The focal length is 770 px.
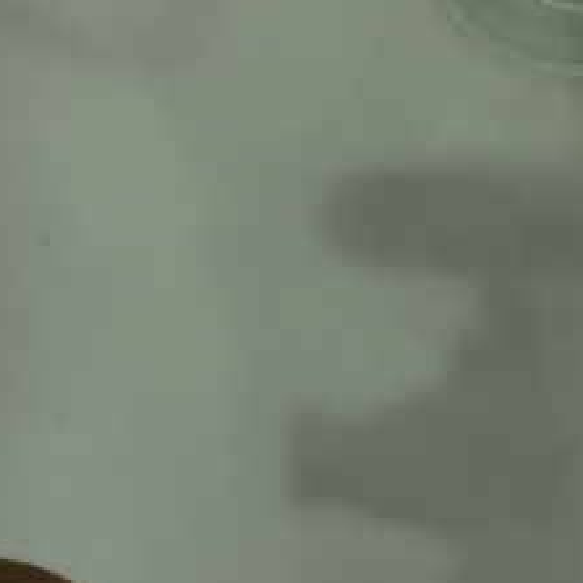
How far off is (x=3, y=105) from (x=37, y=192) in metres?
0.03

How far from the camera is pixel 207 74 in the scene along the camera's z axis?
216 mm

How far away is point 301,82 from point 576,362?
107 millimetres

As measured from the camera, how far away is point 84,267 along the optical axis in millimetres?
225

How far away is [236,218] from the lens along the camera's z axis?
0.22 metres

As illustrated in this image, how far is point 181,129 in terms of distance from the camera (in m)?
0.22

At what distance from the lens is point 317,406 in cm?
21.4

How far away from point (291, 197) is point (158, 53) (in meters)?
0.05

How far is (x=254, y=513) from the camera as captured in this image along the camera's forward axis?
0.22m

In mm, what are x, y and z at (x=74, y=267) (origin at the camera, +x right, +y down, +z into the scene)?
(-59, -7, 225)

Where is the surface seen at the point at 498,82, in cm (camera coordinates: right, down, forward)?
(5.6, -5.6, 20.2)

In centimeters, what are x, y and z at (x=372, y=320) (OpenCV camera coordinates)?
(2.3, 0.8, 21.1)

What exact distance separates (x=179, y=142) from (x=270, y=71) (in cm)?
3.2

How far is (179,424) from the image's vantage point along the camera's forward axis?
0.727 feet

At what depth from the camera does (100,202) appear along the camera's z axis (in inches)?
8.79

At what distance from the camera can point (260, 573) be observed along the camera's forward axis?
219 millimetres
